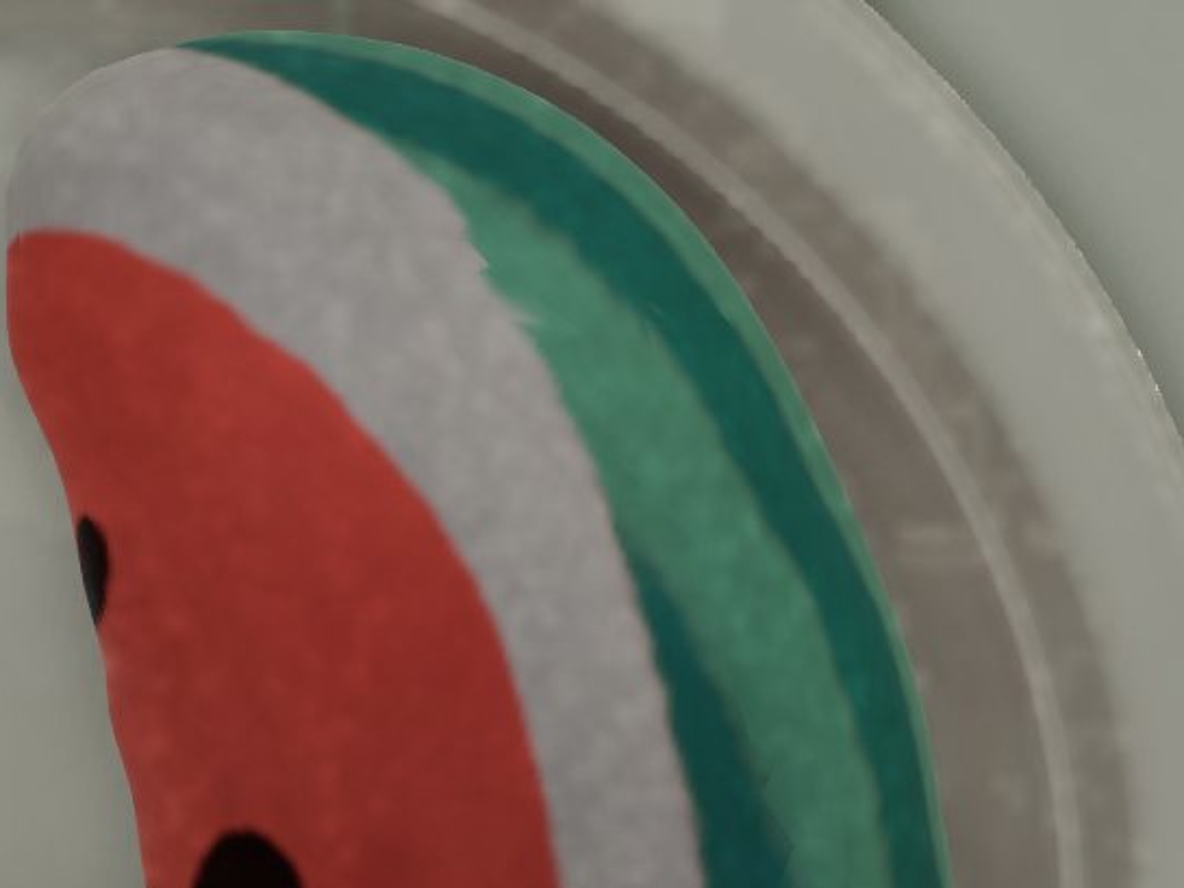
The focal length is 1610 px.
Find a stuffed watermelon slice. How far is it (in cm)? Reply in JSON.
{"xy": [481, 582], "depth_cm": 8.2}
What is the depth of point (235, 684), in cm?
8.7
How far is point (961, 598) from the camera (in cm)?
11.7
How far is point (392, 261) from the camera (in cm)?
8.3
